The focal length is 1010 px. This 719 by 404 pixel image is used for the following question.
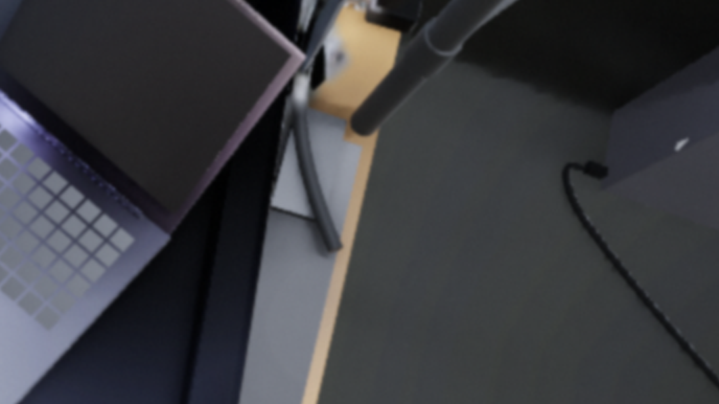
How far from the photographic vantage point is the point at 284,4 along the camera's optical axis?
3.169 ft

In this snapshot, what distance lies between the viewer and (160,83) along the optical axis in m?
0.822

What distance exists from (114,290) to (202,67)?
209mm

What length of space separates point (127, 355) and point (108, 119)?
0.664 feet

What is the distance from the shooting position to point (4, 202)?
2.817 feet

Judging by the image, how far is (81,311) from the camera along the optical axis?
2.793ft

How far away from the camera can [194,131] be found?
82.9cm

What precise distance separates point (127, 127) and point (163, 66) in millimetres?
70

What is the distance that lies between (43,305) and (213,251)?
0.150 meters

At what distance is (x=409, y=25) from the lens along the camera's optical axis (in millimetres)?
1243

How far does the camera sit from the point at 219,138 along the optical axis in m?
0.824

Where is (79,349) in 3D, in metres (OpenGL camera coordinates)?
(-0.238, -0.125, -0.858)

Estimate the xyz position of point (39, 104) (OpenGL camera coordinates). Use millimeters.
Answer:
(-277, 85, -871)

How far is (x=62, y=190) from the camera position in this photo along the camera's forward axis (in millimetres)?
874

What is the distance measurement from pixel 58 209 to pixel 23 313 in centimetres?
9.3

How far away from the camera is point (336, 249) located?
3.743 ft

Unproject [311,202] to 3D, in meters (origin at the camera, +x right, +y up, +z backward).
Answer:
(-0.055, 0.000, -1.147)
